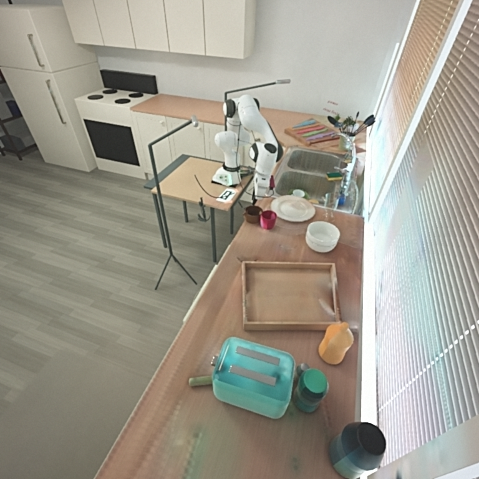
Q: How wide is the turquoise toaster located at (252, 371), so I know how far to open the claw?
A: 0.26 metres
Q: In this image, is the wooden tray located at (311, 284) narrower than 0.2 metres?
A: no
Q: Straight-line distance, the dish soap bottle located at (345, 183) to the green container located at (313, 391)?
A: 1.23 metres
